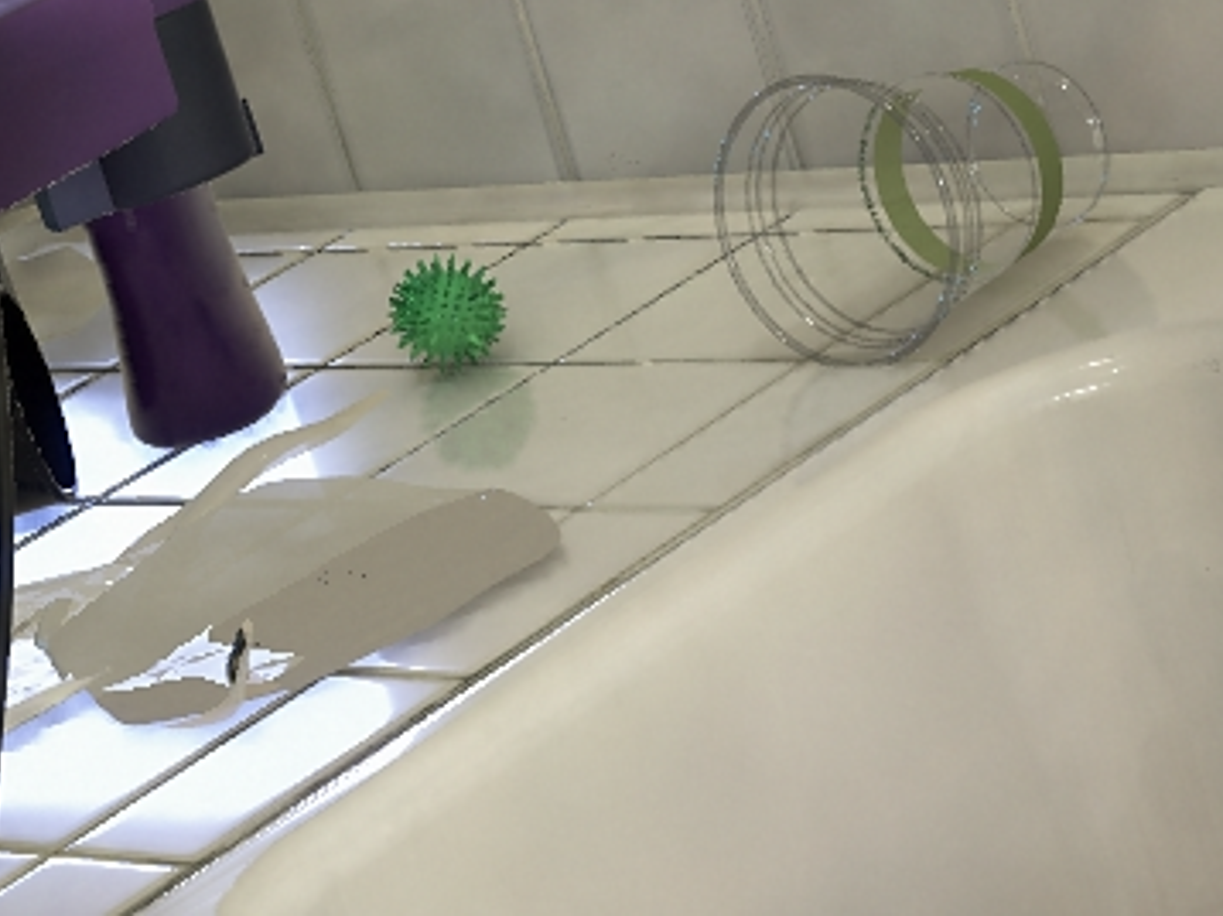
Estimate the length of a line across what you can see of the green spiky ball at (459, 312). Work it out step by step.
Real size ~ 3.6 cm
Endpoints: (389, 312), (497, 312)
Apparent size = 497 - 389 = 108 px
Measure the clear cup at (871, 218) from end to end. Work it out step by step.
Real size ~ 12.5 cm
Endpoints: (718, 231), (1099, 201)
Apparent size = sqrt((1099 - 718)**2 + (231 - 201)**2) = 382 px
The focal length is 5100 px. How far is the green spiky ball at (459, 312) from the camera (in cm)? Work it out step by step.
Depth = focal length * real size / apparent size = 5100 * 3.6 / 108 = 170.0 cm
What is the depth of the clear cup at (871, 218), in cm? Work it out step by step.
Depth = focal length * real size / apparent size = 5100 * 12.5 / 382 = 166.9 cm
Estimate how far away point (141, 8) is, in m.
0.750
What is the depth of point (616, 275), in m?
1.748
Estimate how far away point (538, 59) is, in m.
1.828
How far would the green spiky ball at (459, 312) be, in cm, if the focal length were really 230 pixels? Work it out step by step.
Depth = focal length * real size / apparent size = 230 * 3.6 / 108 = 7.7 cm
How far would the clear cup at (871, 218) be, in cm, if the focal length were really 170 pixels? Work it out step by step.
Depth = focal length * real size / apparent size = 170 * 12.5 / 382 = 5.6 cm
